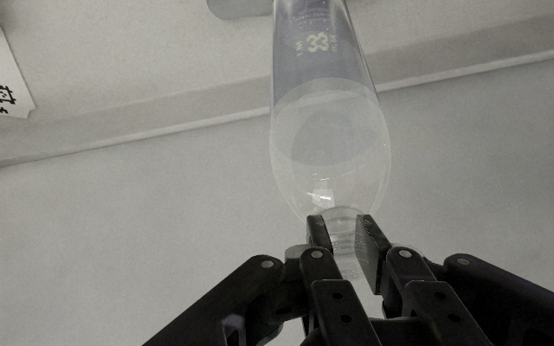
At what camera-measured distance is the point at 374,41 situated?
1.869 ft

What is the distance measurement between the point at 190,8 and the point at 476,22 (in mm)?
458

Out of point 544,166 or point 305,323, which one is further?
point 544,166

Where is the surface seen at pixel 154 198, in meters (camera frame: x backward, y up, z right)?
(-0.474, -0.036, -0.171)

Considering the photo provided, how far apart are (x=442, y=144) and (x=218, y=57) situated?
1.261ft

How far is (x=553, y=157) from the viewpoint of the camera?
1.230 ft

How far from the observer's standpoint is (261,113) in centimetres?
54.9

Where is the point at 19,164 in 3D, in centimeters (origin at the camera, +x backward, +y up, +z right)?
(-61.7, 1.5, -46.8)

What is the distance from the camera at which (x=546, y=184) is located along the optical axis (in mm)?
355

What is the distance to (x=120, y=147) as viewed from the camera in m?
0.581

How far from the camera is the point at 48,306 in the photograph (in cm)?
39.0

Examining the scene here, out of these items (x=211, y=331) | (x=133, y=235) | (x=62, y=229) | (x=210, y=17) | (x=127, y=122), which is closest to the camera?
(x=211, y=331)

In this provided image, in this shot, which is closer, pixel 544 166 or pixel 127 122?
pixel 544 166

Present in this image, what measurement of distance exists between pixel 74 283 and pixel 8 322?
78 millimetres

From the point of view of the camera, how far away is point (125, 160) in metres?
0.552

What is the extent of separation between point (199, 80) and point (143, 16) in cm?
13.4

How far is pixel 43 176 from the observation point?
572mm
